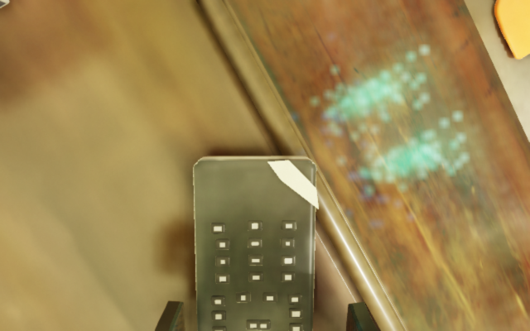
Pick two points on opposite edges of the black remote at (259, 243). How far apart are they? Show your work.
Physical size ≈ 5.0 cm
Edges: (195, 243), (314, 243)
Apparent size = 314 − 195 = 119 px
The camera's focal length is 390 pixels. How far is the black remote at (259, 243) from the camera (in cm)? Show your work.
Distance from the camera = focal length × physical size / apparent size = 390 × 5.0 / 119 = 16.4 cm
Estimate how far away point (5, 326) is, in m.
0.196
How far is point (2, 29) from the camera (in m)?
0.176
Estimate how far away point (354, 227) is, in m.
0.199
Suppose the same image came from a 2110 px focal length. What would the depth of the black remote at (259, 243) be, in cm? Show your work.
Distance from the camera = focal length × physical size / apparent size = 2110 × 5.0 / 119 = 88.7 cm
